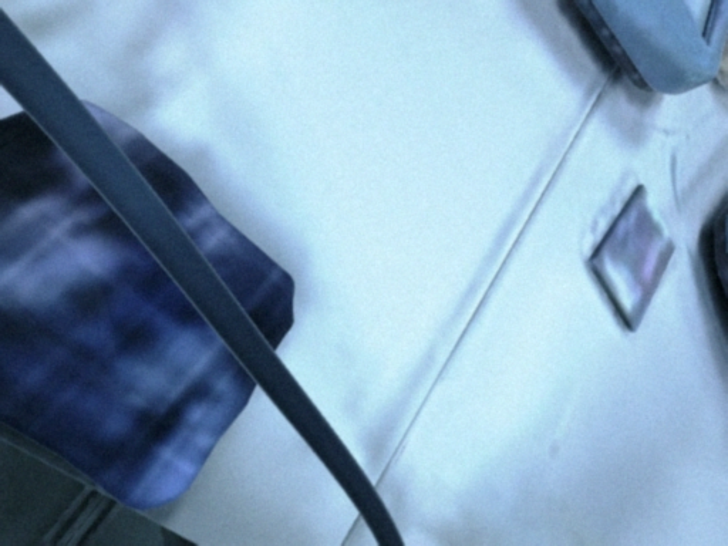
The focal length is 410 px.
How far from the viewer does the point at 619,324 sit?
9.04 inches

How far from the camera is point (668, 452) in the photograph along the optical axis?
0.24 m

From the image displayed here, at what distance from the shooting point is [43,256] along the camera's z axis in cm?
8.0

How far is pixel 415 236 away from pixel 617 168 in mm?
170

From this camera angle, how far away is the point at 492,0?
0.21m

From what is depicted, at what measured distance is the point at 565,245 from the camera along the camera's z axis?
0.21 meters

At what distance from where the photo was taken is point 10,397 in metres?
0.07

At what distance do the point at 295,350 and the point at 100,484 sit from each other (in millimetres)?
62

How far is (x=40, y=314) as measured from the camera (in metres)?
0.08

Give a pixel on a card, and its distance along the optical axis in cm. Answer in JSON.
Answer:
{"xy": [640, 232], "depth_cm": 24.7}

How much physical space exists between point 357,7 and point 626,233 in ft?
0.63

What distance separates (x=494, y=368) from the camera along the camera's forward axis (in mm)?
176

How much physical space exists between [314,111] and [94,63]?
66 millimetres

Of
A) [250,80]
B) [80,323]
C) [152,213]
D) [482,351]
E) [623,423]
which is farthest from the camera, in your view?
[623,423]

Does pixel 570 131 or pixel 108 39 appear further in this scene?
pixel 570 131

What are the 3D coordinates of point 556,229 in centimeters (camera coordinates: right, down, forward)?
(10.0, -2.3, 21.1)

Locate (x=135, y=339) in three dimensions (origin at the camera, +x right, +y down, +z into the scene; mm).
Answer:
(-48, 14, 85)

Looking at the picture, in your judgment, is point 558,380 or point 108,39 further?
point 558,380
